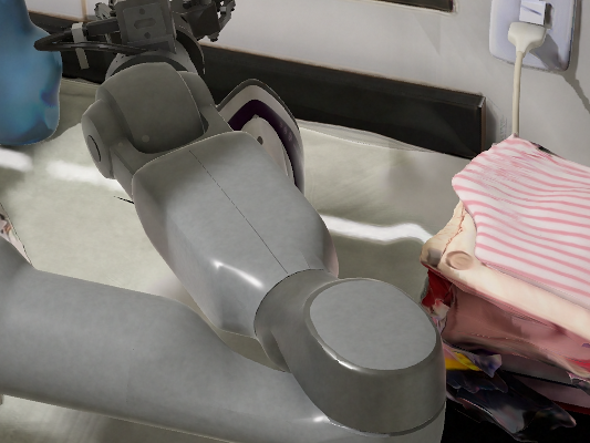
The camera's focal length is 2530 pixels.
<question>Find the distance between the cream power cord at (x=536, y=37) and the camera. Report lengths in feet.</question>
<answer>7.8ft</answer>
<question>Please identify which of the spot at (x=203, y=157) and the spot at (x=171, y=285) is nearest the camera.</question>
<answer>the spot at (x=203, y=157)</answer>
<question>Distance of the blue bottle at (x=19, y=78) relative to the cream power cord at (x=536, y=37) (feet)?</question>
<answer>1.7ft</answer>
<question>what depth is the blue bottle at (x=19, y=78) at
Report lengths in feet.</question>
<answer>8.2ft</answer>
